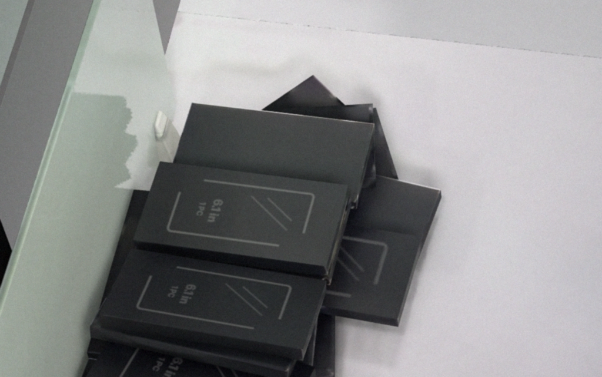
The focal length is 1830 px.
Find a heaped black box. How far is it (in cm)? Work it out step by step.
Pixel: (207, 300)
Edges: (113, 285), (316, 321)
Span in the image = √((316 − 113)² + (321 − 285)²) = 206 px
Actual span ≈ 18.6 cm
Distance from the camera = focal length × actual span / span in the image = 1830 × 18.6 / 206 = 165.2 cm
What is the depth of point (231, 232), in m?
1.68
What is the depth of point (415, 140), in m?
1.85
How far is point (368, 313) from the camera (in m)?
1.65
